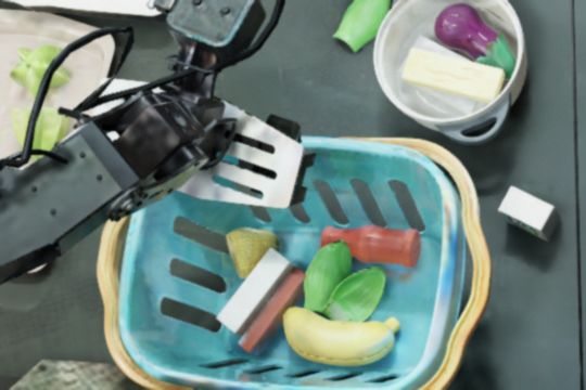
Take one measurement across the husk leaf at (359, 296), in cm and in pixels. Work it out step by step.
Physical size ≈ 3.5 cm
Endpoints: (339, 283), (376, 307)
Size in the image = √((376 − 339)² + (307 − 283)²) = 44 px
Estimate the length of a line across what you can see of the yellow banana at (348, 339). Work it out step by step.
Physical size ≈ 8.4 cm
Endpoints: (285, 332), (393, 344)
Size in the image = √((393 − 285)² + (344 − 332)²) = 109 px
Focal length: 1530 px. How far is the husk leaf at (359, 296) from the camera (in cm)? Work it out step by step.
Depth = focal length × physical size / size in the image = 1530 × 3.5 / 44 = 121.7 cm
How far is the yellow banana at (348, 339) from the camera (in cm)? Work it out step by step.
Depth = focal length × physical size / size in the image = 1530 × 8.4 / 109 = 117.9 cm
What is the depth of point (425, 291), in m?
1.180
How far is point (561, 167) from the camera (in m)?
1.177
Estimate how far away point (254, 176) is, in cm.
97.0
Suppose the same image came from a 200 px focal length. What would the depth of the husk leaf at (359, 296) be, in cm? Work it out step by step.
Depth = focal length × physical size / size in the image = 200 × 3.5 / 44 = 15.9 cm
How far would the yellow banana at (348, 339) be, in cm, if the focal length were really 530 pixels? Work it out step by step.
Depth = focal length × physical size / size in the image = 530 × 8.4 / 109 = 40.8 cm
